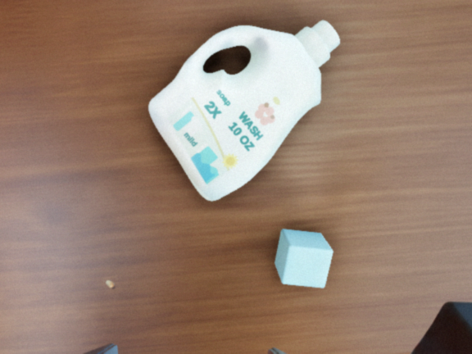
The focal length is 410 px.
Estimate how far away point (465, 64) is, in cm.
21.3
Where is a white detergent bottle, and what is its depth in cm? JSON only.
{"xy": [236, 115], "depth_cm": 18.7}
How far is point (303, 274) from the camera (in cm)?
22.1
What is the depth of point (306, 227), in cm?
23.8
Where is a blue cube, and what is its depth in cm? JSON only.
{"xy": [300, 253], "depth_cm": 21.7}
